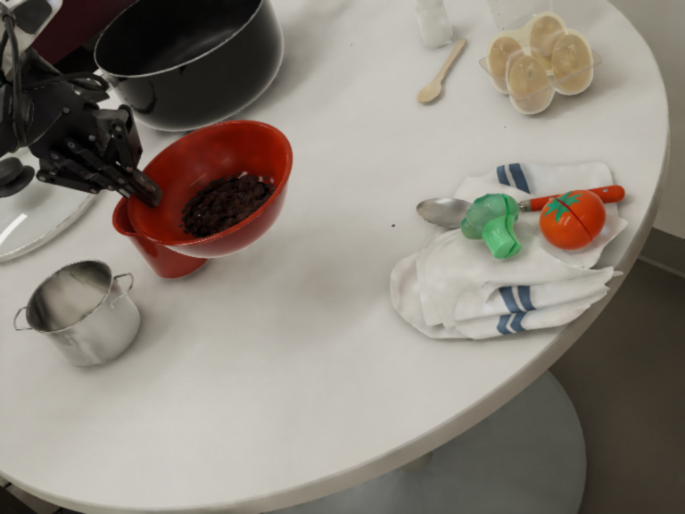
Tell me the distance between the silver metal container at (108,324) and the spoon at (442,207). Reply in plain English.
They're about 35.3 cm apart.
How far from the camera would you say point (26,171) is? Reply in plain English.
Looks like 108.1 cm.
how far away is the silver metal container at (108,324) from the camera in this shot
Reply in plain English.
The depth is 82.1 cm.
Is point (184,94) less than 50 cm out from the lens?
Nope.
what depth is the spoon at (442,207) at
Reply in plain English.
82.3 cm or so.
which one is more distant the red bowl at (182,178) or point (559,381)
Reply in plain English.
Point (559,381) is the farther one.
